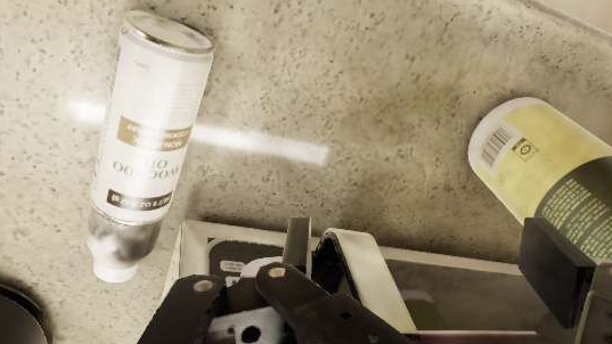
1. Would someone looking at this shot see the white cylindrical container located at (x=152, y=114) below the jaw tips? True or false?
False.
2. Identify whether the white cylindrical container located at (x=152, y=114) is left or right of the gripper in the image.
Left!
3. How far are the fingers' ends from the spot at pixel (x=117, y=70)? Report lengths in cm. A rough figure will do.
It measures 19 cm.
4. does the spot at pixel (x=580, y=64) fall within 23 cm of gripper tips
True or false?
false
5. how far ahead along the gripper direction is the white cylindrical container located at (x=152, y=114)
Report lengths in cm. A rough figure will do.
That'd be 10 cm.
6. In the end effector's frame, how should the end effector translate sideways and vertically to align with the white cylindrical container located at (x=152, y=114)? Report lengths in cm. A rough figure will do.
Move the gripper 14 cm to the left and 3 cm up.
